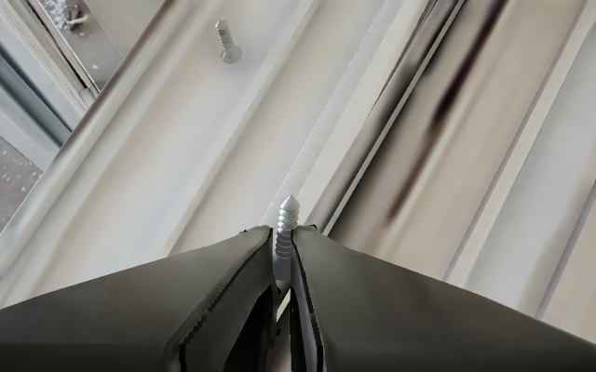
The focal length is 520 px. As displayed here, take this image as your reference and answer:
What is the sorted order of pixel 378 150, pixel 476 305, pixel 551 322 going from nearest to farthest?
pixel 476 305
pixel 551 322
pixel 378 150

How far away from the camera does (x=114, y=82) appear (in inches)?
6.88

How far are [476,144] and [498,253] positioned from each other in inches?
1.35

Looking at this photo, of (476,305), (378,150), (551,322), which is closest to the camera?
(476,305)

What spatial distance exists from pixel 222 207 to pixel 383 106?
2.35 inches

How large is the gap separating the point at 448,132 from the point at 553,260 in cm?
4.8

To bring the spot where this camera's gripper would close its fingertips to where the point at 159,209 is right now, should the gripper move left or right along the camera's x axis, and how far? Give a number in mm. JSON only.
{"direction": "left", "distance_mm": 40}

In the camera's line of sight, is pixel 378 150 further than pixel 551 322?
Yes

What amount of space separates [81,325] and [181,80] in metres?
0.150

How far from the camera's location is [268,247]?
0.087 m

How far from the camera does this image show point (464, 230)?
0.500ft

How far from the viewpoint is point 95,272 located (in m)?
0.158

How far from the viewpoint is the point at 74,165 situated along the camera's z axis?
0.550 ft

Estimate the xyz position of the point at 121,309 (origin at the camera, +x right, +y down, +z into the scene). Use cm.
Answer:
(-1.4, 1.0, 4.1)

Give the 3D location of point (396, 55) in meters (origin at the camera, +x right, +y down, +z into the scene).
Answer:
(0.041, -0.055, 0.218)

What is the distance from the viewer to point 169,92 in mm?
176

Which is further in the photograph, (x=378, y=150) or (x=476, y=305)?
(x=378, y=150)

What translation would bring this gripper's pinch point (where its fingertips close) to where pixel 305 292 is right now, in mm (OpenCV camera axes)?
(4, -4, -57)

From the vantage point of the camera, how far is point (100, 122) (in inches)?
6.73

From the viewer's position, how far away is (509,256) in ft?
0.490

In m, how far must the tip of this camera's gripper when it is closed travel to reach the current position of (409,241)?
0.059

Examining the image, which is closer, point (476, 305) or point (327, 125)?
point (476, 305)

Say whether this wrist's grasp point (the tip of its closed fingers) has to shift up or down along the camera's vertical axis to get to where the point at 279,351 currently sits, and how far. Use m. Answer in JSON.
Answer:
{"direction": "down", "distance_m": 0.032}

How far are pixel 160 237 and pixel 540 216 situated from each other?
0.370 ft

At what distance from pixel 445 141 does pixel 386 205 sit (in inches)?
1.10

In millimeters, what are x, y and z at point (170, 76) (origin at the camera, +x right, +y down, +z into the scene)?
(-44, -38, 178)

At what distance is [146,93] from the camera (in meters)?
0.177
